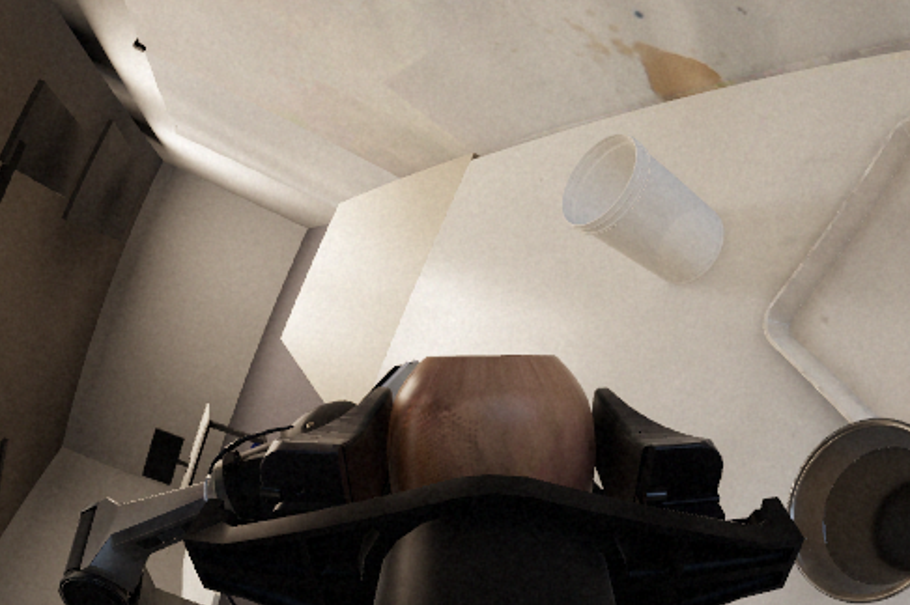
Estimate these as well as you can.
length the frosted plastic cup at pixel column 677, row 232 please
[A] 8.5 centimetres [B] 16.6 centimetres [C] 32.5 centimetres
[B] 16.6 centimetres
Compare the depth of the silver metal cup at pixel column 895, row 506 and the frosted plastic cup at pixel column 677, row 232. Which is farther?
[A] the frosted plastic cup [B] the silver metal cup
[A] the frosted plastic cup
